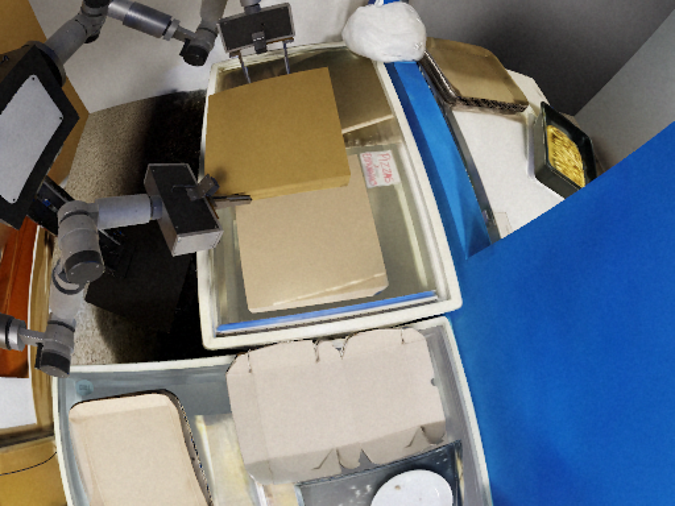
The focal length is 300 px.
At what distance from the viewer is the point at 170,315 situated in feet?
3.711

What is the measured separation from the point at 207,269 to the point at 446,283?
616 mm

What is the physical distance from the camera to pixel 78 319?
1.303m

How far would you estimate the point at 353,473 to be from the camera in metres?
0.580

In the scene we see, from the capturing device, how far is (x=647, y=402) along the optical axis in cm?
22.8

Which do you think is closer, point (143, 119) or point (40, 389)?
point (40, 389)

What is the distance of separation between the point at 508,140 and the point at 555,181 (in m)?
0.225

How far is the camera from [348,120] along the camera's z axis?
0.896 metres

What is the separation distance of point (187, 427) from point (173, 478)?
15.4 centimetres

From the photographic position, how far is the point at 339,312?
2.385ft

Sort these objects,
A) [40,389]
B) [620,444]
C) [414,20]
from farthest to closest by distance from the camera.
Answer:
1. [40,389]
2. [414,20]
3. [620,444]

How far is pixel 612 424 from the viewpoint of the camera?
0.930ft

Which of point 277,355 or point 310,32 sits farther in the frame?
point 310,32

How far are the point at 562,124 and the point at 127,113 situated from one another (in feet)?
9.009

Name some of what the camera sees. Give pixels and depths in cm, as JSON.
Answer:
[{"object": "flat box blank", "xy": [373, 374], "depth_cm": 70.4}, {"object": "brown box", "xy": [255, 139], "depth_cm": 57.5}, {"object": "large rectangular container", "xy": [458, 365], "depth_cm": 74.5}, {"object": "white plastic bag", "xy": [377, 27], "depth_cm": 82.6}]

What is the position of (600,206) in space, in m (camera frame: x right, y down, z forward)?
(0.388, -0.069, 0.327)

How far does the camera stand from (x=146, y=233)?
4.014 ft

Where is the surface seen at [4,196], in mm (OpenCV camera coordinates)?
(-615, -103, 310)
